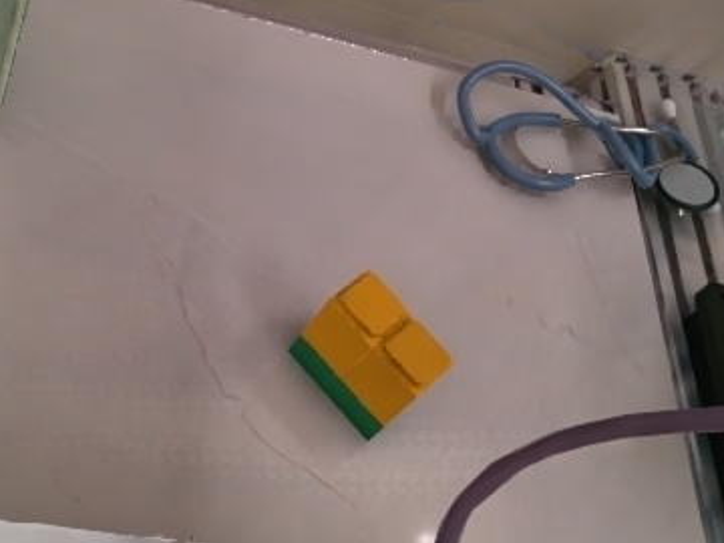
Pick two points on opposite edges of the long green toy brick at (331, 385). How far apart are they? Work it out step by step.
Actual span ≈ 6.4 cm
Edges: (293, 342), (375, 434)
Apparent span = √((375 - 293)² + (434 - 342)²) = 123 px
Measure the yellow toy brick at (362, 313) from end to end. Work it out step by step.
Actual span ≈ 5.1 cm
Edges: (319, 354), (389, 289)
Apparent span = √((389 - 319)² + (354 - 289)²) = 96 px
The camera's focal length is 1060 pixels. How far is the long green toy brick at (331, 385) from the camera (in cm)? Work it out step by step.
Distance from the camera = focal length · actual span / apparent span = 1060 · 6.4 / 123 = 55.2 cm
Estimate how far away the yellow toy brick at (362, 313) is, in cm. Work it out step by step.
Distance from the camera = focal length · actual span / apparent span = 1060 · 5.1 / 96 = 56.3 cm
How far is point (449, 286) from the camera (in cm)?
62.8
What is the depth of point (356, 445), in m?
0.549
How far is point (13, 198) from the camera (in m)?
0.552
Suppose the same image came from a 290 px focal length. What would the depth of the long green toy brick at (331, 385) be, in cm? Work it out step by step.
Distance from the camera = focal length · actual span / apparent span = 290 · 6.4 / 123 = 15.1 cm
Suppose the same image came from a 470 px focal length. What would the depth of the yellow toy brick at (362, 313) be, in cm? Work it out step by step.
Distance from the camera = focal length · actual span / apparent span = 470 · 5.1 / 96 = 25.0 cm
